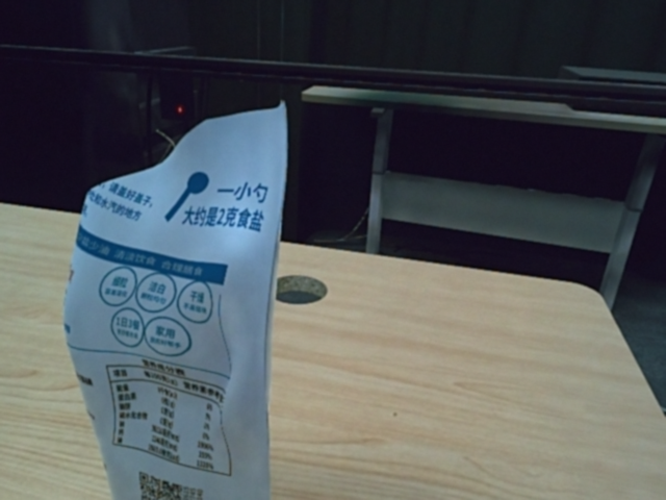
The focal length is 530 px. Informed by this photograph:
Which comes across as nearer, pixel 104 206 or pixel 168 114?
pixel 104 206

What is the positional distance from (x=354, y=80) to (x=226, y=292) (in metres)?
1.040

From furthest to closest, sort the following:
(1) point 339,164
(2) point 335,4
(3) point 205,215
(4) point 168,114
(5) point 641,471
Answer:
(1) point 339,164, (2) point 335,4, (4) point 168,114, (5) point 641,471, (3) point 205,215

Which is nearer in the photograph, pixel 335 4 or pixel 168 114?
pixel 168 114

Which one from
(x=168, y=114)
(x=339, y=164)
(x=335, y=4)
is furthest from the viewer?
(x=339, y=164)

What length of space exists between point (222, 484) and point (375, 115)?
1.280m

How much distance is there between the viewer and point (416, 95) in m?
1.518

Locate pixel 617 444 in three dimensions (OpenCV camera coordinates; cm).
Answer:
(15.8, 10.8, 29.6)

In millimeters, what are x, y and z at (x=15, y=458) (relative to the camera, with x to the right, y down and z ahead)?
(-157, 103, 263)

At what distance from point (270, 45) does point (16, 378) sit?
1.740 meters

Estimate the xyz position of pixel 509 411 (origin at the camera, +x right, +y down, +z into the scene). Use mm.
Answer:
(104, 96, 315)

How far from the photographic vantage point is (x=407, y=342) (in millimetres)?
376

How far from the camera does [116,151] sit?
1584 mm

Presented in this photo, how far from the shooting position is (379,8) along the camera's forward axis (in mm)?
1796

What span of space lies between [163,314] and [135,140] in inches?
60.93

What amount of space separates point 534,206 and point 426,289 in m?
1.302

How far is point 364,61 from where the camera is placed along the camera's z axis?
74.02 inches

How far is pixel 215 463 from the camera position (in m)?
0.152

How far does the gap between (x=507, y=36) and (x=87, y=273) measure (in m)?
1.886

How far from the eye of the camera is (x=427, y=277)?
470mm

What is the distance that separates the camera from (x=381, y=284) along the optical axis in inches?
17.82

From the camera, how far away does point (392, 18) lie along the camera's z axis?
5.988 ft

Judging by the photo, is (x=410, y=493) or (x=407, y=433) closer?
(x=410, y=493)
